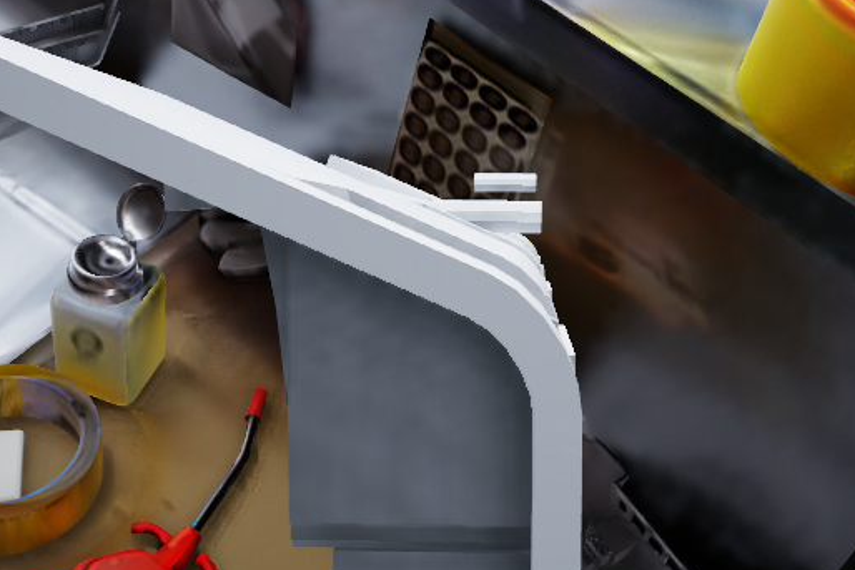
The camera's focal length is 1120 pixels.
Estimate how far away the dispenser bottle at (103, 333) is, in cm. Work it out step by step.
Physical size: about 6.7 cm
Opposite edges: (51, 333), (164, 333)
Apparent size = 164 - 51 = 113 px
Distance from the camera = focal length * physical size / apparent size = 1120 * 6.7 / 113 = 66.4 cm
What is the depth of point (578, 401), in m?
0.054
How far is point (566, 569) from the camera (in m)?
0.055
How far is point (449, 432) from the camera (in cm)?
6.2
